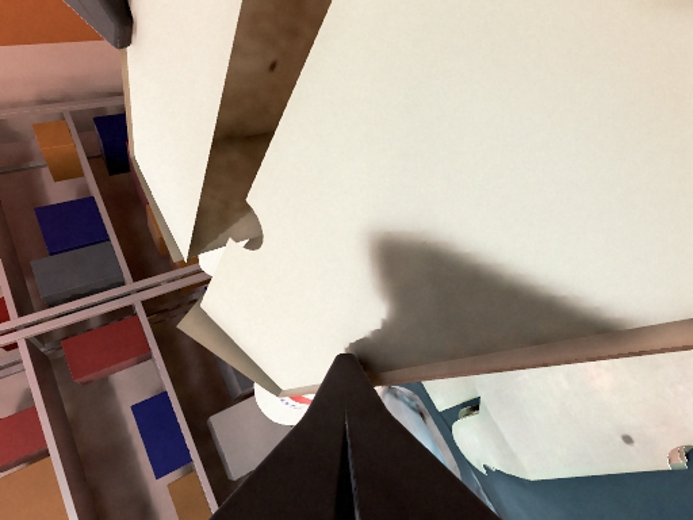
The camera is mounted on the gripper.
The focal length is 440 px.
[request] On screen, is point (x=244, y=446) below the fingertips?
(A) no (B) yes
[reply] (B)
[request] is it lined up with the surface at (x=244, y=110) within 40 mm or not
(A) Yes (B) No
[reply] (B)
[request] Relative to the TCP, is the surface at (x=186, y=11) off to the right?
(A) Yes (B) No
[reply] (B)
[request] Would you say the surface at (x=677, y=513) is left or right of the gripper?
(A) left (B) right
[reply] (B)
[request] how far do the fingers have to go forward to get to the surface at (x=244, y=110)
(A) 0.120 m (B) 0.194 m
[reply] (A)
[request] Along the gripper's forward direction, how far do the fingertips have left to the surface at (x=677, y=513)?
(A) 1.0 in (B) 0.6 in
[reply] (A)
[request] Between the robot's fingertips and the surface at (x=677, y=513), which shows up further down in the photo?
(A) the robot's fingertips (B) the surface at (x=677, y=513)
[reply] (B)
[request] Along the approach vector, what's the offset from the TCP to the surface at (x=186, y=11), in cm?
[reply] 1.4 cm.
